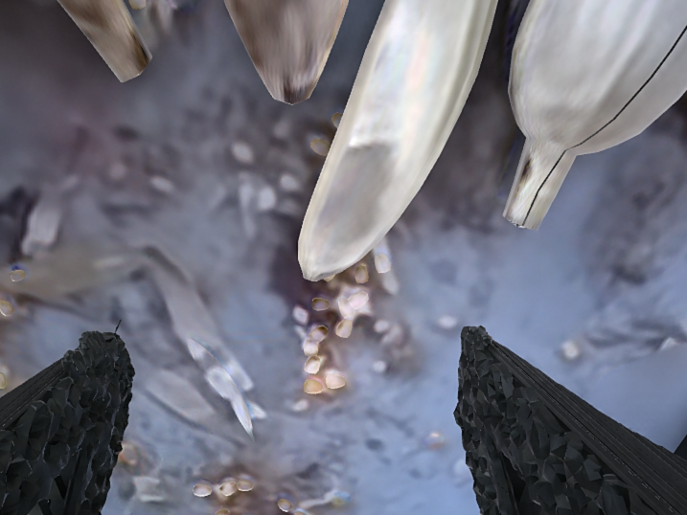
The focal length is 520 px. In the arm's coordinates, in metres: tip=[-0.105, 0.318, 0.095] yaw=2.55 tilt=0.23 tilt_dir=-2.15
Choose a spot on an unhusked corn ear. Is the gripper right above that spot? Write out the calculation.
Unhusked corn ear: at (435, 66)
Going straight down, the gripper lands at: (297, 192)
Offset right in the image: about 0.049 m
Offset up in the image: about 0.055 m
Image right, in the arm's axes = (cos(yaw), sin(yaw)) = (cos(2.55), sin(2.55)) = (-0.830, 0.558)
Image up, in the arm's axes = (-sin(yaw), cos(yaw)) = (-0.558, -0.830)
Move = offset right * image right + offset up * image up = 0.049 * (-0.830, 0.558) + 0.055 * (-0.558, -0.830) = (-0.071, -0.018) m
New position = tip + move = (-0.105, 0.318) + (-0.071, -0.018) = (-0.176, 0.300) m
Distance to move = sqrt((-0.071)^2 + (-0.018)^2) = 0.073 m
Lined up (within 0.02 m)? 0.073 >= 0.02, so no
